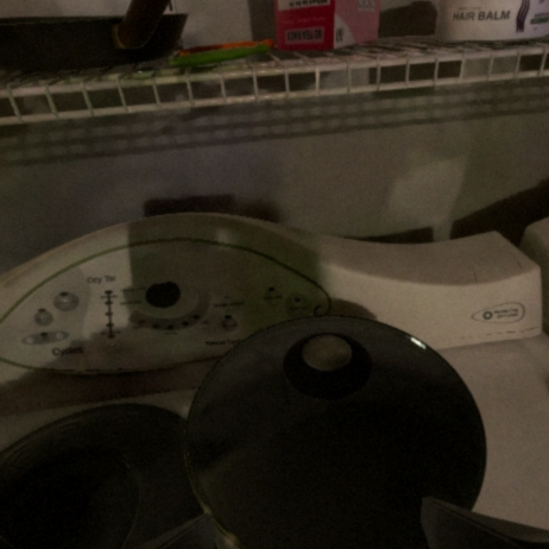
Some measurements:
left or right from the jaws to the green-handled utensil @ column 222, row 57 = left
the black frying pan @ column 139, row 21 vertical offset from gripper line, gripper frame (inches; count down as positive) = -8.0
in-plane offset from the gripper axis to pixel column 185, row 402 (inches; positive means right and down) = (-4.8, 5.6)
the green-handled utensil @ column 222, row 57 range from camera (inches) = 13.0
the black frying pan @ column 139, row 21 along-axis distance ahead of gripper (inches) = 8.5
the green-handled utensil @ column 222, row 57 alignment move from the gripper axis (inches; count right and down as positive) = (-2.5, -7.4)
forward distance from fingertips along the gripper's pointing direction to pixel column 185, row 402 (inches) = 9.8
